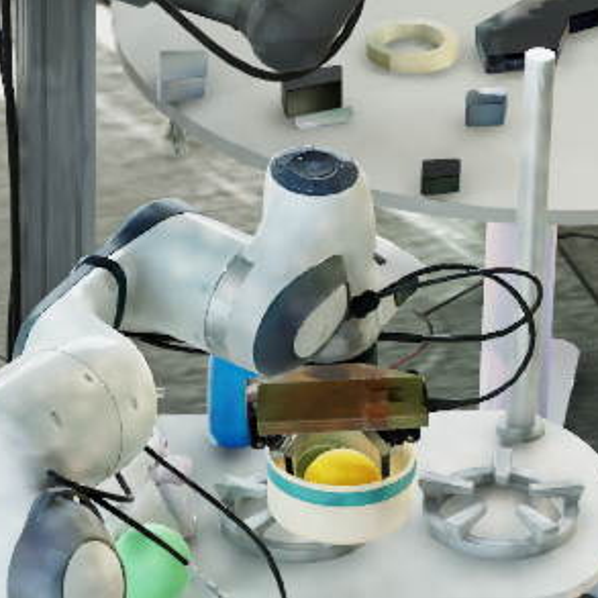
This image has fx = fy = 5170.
Seen from the camera, which is farther off, the spot at (252, 252) or the black angular block at pixel (547, 21)?
the black angular block at pixel (547, 21)
the depth at the spot at (329, 323), in m?
3.98 m
How far from the camera would you say the spot at (27, 3) is, in m?
5.89 m
For the spot at (17, 180) and the spot at (39, 327), whose distance to the camera is larger?
the spot at (17, 180)
If I'm looking through this camera, how far away is the spot at (290, 423), in m?
4.04 m
how far away is the black angular block at pixel (547, 21) from the spot at (17, 180)
Measure in m.
0.65 m
What distance separates the spot at (66, 580) from the camera, in m?
3.63 m
